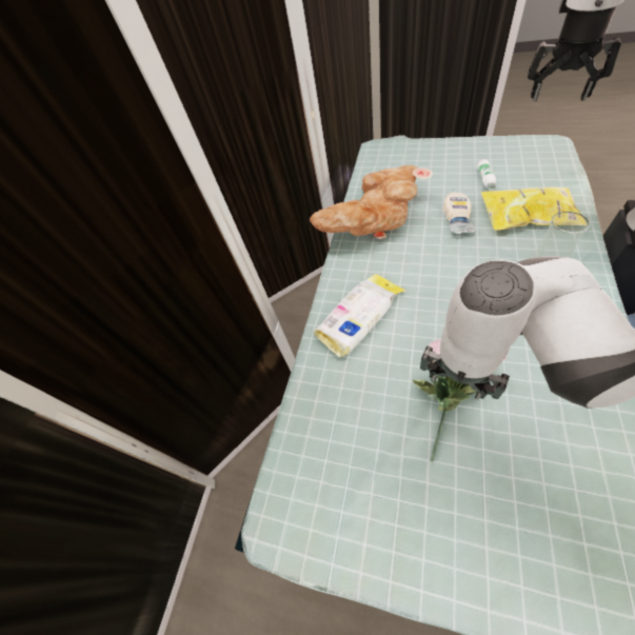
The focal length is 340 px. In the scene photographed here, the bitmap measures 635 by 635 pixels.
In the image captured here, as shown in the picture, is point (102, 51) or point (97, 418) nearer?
point (102, 51)

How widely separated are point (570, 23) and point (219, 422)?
4.553 ft

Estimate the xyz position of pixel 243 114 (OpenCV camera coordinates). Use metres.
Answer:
(-0.259, -0.718, 1.197)

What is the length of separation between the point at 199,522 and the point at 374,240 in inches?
48.16

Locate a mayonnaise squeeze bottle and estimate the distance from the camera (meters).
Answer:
(452, 210), 0.989 meters

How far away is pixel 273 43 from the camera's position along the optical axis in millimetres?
1108

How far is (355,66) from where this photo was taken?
1.470 meters

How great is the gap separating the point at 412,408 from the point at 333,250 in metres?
0.528

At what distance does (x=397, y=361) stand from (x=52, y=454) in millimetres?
779

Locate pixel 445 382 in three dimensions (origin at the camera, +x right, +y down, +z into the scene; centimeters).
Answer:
(26.2, 13.2, 69.0)

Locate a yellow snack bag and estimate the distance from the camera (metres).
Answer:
[541, 210], 0.927 metres

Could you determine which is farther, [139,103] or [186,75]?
[186,75]

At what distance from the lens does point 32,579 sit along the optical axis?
70.9 cm

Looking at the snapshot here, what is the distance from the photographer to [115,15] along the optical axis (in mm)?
491

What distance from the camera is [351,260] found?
3.260 ft

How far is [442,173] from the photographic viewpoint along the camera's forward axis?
1.162m

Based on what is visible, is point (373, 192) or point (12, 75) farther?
point (373, 192)

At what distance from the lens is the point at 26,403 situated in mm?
676

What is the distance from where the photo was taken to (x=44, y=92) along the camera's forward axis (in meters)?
0.489

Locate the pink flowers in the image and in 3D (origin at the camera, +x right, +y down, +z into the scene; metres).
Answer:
(442, 394), at (0.252, 0.154, 0.680)

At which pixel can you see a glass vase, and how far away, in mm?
(573, 224), 666 mm
